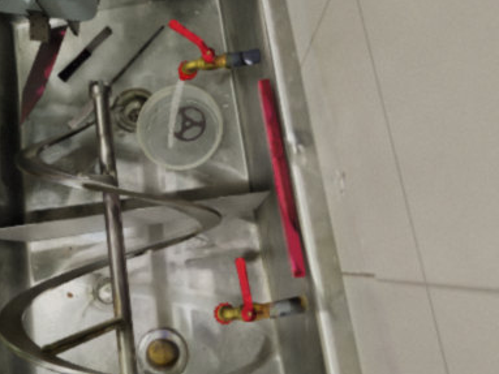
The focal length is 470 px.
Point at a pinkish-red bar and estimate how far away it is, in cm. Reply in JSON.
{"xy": [266, 97], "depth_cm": 73.4}
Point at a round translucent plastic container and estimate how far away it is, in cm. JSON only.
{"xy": [149, 120], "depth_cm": 128.2}
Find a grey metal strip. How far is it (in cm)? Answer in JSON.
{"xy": [97, 222], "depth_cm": 102.6}
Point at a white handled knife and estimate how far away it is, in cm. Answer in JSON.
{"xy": [41, 65], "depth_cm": 74.9}
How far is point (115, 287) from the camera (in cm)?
87.4
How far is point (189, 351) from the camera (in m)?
1.16
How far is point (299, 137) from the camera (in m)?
0.70
